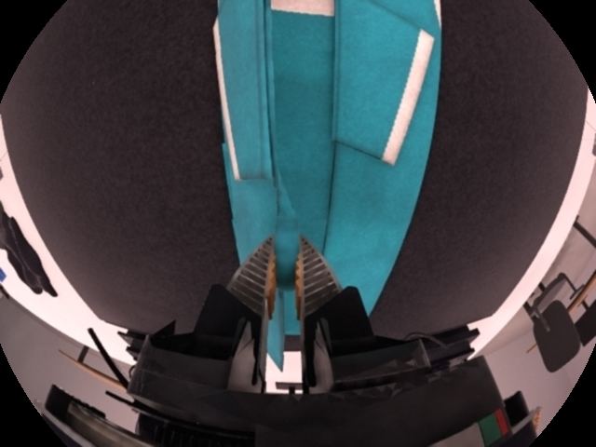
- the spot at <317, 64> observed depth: 12.4 centimeters.
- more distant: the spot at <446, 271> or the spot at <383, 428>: The spot at <446, 271>.
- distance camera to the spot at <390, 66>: 11.8 centimeters.
